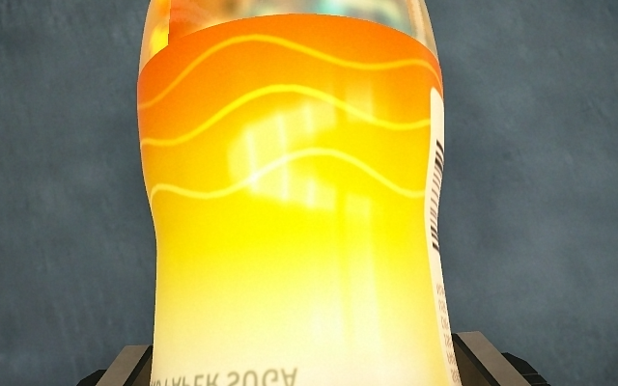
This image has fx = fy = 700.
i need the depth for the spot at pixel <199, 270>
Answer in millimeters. 120mm.
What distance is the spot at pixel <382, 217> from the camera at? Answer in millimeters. 122mm.
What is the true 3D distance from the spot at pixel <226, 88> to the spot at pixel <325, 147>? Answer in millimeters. 21mm.
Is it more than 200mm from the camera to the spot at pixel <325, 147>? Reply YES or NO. NO.
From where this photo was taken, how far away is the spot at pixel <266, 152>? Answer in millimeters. 119mm.
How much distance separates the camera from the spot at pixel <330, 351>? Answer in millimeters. 110mm.
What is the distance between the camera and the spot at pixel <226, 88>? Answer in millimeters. 123mm.
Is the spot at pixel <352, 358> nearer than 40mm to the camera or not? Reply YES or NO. NO.
